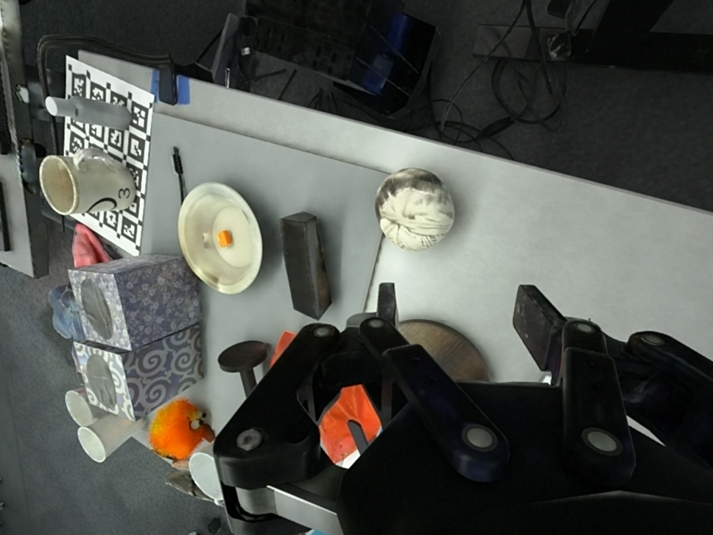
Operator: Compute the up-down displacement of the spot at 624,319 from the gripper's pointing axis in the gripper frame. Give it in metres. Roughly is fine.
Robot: down by 0.10 metres
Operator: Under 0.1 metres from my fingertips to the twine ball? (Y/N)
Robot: N
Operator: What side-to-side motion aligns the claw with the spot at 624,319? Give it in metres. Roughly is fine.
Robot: right by 0.21 metres
